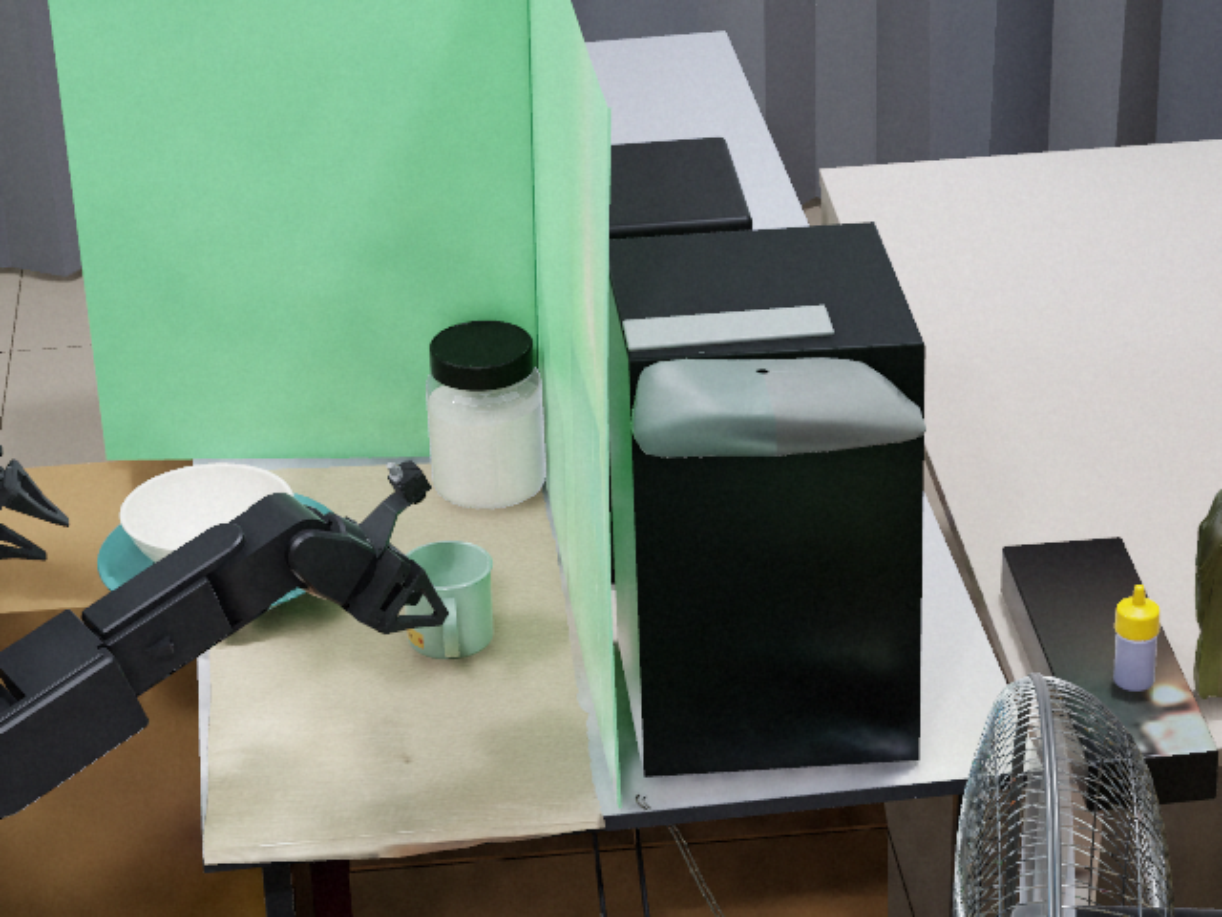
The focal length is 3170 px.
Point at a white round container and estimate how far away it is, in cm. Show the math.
Location: (505, 440)
Edge pixels: (429, 442), (543, 436)
Apparent span = √((543 − 429)² + (442 − 436)²) = 114 px
Real span ≈ 11.6 cm
Depth = focal length × real span ÷ apparent span = 3170 × 11.6 ÷ 114 = 322.6 cm
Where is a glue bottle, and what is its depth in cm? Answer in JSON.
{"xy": [1135, 658], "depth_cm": 280.5}
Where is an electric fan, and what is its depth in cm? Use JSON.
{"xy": [1054, 885], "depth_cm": 233.2}
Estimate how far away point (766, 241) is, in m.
2.792
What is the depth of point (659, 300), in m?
2.698
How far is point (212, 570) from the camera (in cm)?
265.4
